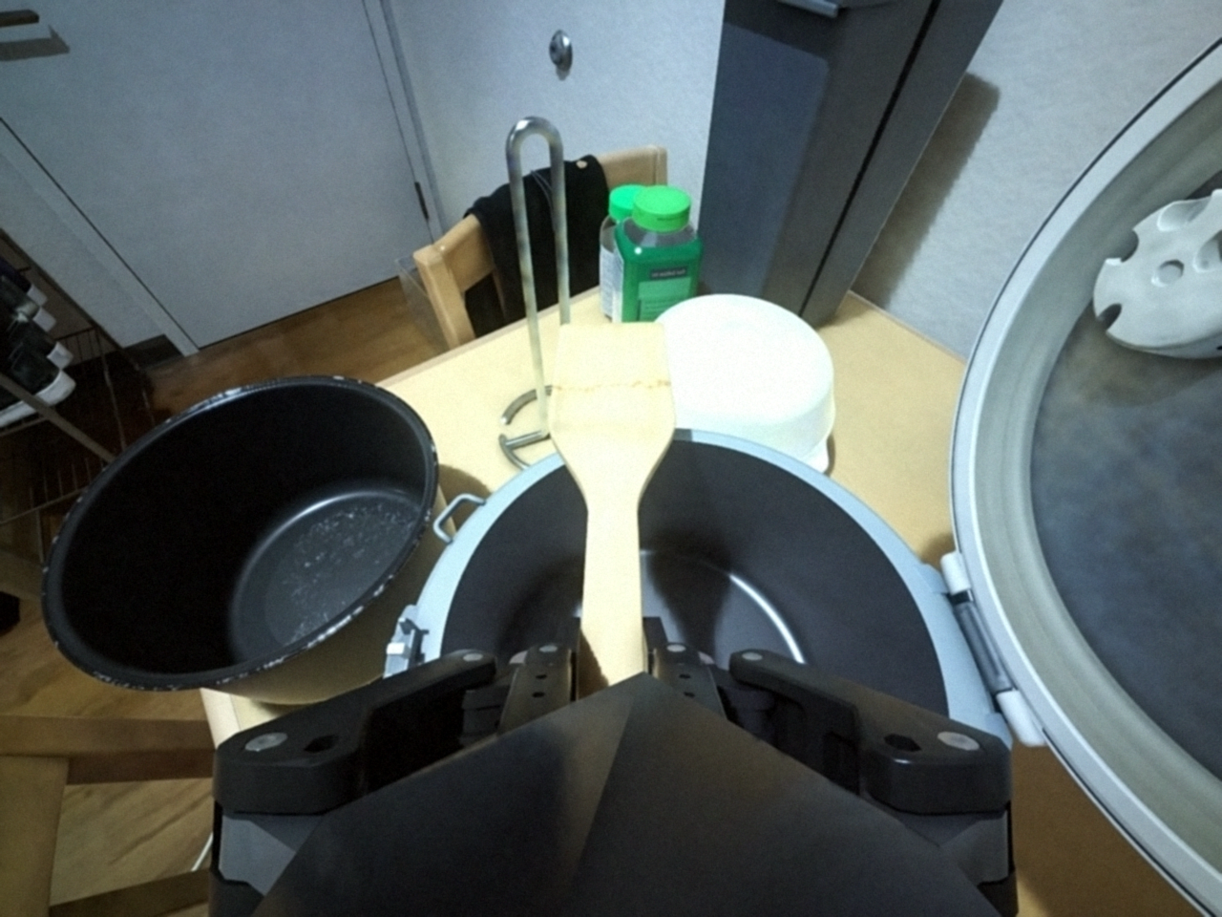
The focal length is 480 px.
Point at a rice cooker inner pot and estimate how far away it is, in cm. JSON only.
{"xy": [305, 577], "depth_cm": 44.1}
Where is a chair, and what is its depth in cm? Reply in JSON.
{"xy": [464, 263], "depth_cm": 63.2}
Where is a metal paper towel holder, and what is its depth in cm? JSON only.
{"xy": [513, 140], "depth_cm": 30.8}
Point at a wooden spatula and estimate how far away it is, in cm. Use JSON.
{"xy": [610, 393], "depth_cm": 23.3}
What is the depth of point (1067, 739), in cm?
17.9
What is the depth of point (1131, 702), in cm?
16.9
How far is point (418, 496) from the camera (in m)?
0.49
